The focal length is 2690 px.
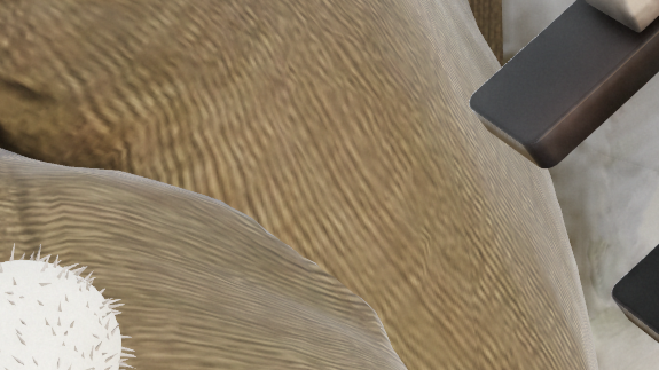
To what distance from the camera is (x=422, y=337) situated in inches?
30.64

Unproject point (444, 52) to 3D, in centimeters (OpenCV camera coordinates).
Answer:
(3.7, -4.3, 86.1)

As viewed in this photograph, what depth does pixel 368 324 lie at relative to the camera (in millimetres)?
654

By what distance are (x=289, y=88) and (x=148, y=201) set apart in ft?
0.373

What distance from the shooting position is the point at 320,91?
757 millimetres

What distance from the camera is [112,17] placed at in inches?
27.37

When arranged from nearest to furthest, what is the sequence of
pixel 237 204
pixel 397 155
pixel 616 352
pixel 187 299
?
1. pixel 187 299
2. pixel 237 204
3. pixel 397 155
4. pixel 616 352

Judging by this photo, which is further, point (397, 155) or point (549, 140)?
point (397, 155)

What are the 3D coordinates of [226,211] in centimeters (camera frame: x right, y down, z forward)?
(-2.5, 0.6, 66.1)

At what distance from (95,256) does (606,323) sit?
475 millimetres

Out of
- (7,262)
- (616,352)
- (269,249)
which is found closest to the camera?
(7,262)

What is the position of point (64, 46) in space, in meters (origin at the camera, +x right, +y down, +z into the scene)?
(-0.067, -0.035, 0.683)

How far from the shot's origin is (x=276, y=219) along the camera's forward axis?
73.7 centimetres

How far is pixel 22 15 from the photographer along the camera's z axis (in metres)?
0.680

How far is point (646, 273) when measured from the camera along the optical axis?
47.5 centimetres

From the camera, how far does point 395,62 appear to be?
2.623 ft

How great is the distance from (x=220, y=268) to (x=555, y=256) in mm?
274

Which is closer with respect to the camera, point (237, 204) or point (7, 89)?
point (7, 89)

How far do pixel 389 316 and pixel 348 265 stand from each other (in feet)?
0.070

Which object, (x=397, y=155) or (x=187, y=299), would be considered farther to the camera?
(x=397, y=155)

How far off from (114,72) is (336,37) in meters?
0.104

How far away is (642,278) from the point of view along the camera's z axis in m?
0.475

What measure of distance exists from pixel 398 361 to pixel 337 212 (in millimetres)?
119
